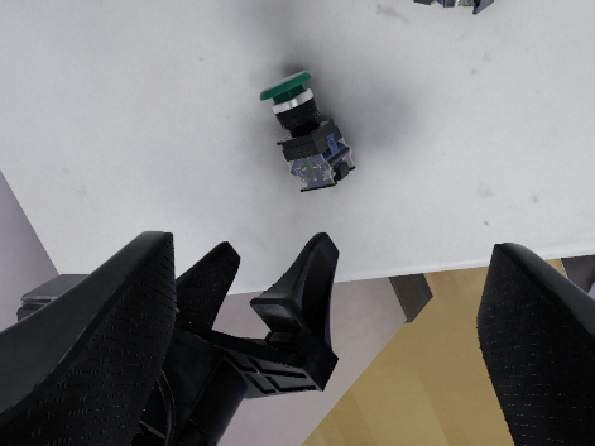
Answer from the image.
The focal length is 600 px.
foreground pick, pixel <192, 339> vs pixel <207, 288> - pixel <192, 339>
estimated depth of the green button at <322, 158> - 40.1 centimetres
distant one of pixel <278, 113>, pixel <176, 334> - pixel <278, 113>
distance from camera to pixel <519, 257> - 11.1 centimetres
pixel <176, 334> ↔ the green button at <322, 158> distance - 15.5 centimetres
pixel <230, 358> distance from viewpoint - 31.5 centimetres
